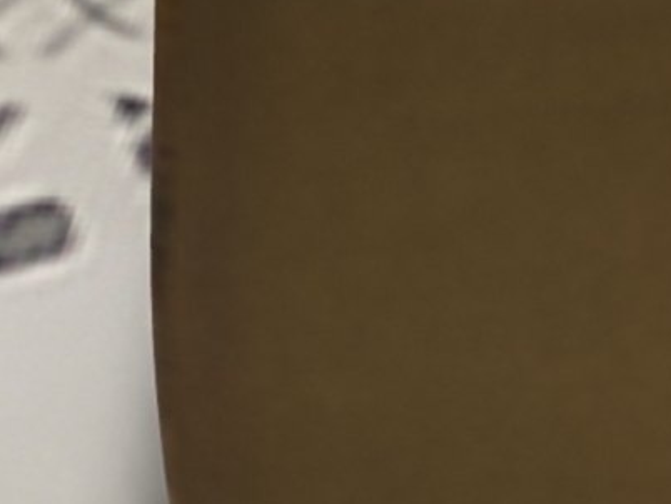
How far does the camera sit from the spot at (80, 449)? 39.4 cm
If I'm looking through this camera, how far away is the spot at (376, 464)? 34.5 cm
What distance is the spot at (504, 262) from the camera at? 32.9 cm
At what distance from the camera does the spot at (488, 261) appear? 32.9 cm
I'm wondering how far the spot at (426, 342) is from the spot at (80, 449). 7.1 cm
